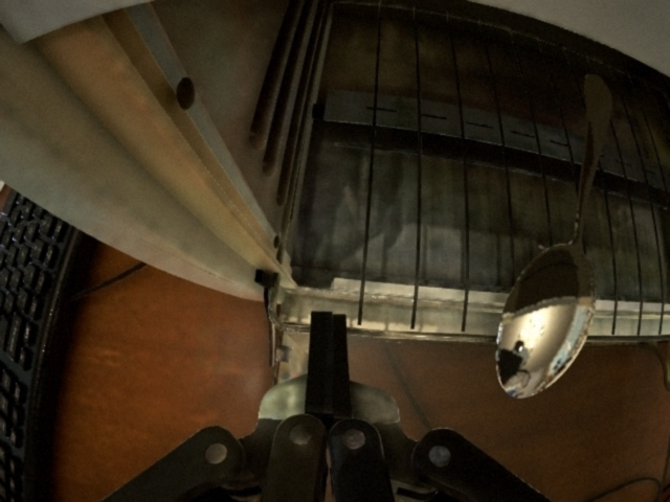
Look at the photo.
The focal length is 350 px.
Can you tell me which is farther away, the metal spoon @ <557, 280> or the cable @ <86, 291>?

the cable

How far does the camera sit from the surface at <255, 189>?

about 10 cm

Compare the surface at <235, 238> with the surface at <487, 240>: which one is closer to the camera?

the surface at <235, 238>

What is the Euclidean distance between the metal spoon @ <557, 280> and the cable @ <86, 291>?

about 26 cm

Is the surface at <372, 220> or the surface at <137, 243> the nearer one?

the surface at <137, 243>

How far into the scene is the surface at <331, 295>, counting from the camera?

about 16 cm

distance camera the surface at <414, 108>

about 17 cm

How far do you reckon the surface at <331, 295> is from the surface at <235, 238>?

about 9 cm

